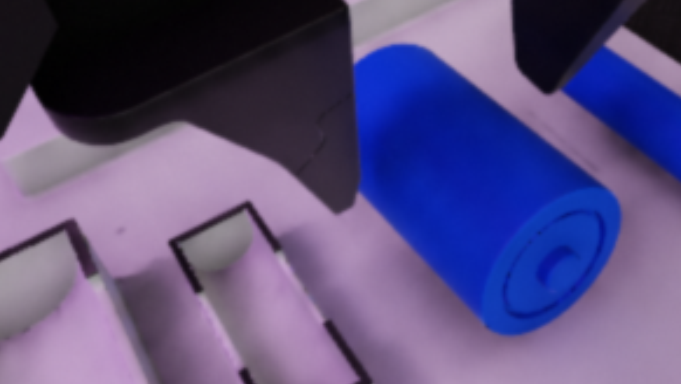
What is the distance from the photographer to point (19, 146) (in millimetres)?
209

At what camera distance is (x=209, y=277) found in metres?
0.183

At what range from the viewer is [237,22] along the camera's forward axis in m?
0.082

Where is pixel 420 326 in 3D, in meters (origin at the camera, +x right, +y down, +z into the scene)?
(0.016, 0.026, 0.165)

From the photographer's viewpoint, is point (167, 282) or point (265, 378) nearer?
point (265, 378)

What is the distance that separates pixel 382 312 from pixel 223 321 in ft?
0.103

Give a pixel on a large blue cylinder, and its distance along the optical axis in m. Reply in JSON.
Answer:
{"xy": [443, 183], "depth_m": 0.149}

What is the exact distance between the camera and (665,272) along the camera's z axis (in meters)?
0.161

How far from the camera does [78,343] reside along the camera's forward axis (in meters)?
0.177

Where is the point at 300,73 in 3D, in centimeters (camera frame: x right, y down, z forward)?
(-0.4, -1.2, 8.8)

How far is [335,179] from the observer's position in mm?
130

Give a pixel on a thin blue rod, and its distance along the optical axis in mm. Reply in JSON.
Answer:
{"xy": [618, 80], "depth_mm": 181}

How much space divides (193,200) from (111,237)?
20 mm

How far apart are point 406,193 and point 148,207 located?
0.076 m

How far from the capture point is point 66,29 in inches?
3.09

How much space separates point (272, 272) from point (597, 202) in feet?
0.230

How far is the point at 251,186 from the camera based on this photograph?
8.00 inches

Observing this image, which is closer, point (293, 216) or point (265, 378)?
point (265, 378)
